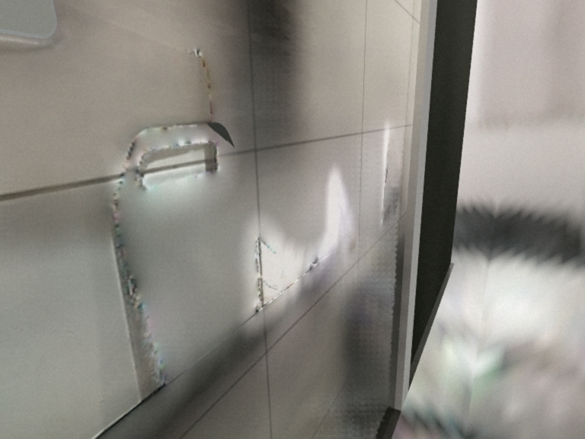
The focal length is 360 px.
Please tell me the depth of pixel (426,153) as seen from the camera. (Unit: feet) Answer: 5.0 feet.
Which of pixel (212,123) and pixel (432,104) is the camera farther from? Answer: Pixel (432,104).
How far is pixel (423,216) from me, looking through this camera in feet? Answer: 5.4 feet.
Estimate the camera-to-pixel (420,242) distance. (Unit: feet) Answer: 5.5 feet.
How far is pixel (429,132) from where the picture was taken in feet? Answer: 5.0 feet.
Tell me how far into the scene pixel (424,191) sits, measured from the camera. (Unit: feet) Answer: 5.2 feet.
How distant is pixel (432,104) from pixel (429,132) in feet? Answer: 0.4 feet.
